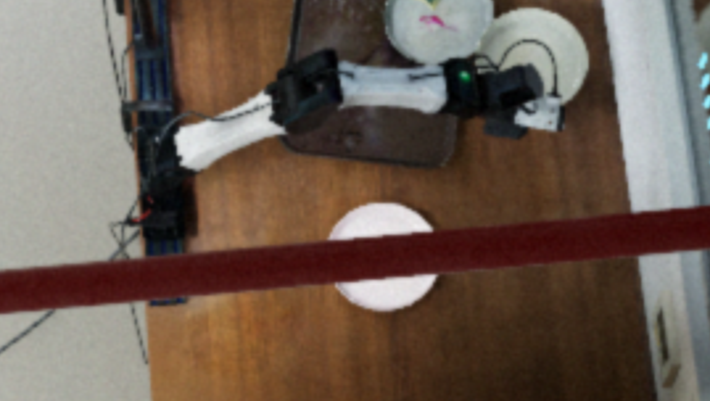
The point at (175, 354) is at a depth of 4.27 metres.
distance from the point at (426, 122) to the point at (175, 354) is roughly 0.58 metres
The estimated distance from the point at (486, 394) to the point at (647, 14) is 0.66 metres.
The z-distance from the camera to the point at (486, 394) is 4.26 metres.
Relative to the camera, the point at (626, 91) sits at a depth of 4.34 metres.
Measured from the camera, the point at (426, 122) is 4.42 metres away.
